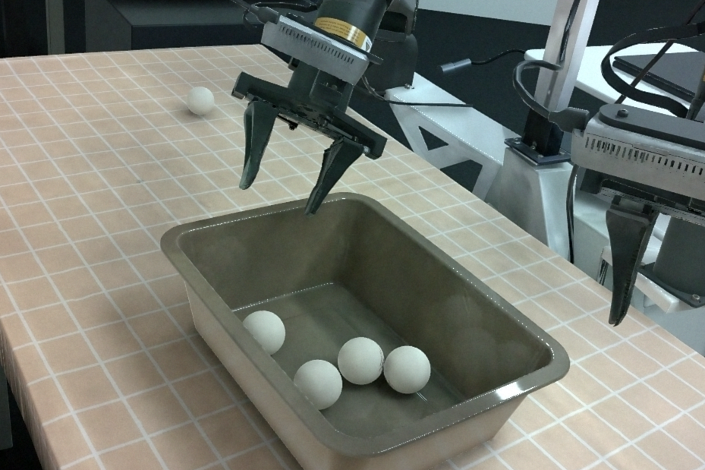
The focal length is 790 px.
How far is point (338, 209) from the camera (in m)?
0.79
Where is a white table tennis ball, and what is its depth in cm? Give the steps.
Location: (365, 353)
Edges: (360, 337), (360, 384)
Size in the image = 384 − 337 = 47 px
Actual size ≈ 3.9 cm
Distance from the camera = focal length × actual size / size in the image = 790 × 3.9 / 47 = 65.6 cm
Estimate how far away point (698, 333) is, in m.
1.35
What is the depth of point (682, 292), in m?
0.83
